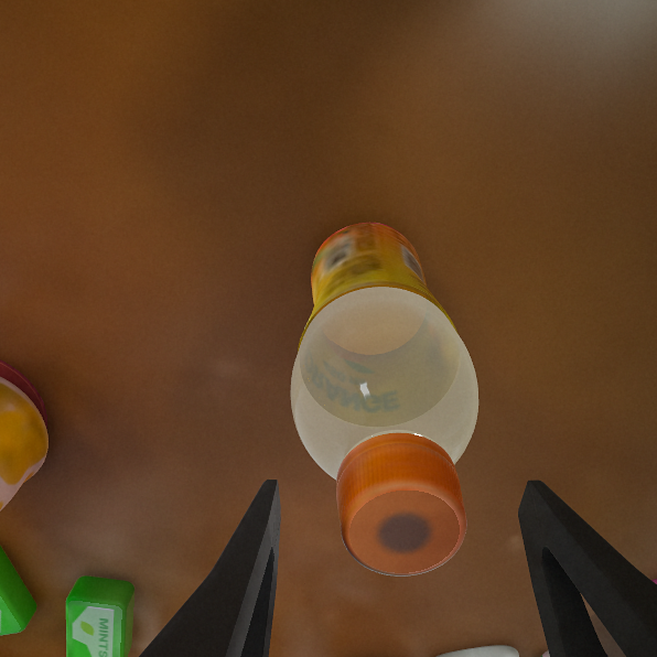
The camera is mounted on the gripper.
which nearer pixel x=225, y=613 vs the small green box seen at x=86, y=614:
pixel x=225, y=613
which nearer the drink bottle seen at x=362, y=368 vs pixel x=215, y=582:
pixel x=215, y=582
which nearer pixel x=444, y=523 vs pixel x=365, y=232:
pixel x=444, y=523
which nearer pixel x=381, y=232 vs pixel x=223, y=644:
pixel x=223, y=644
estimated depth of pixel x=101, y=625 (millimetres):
405
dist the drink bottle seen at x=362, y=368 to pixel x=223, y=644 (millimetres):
82
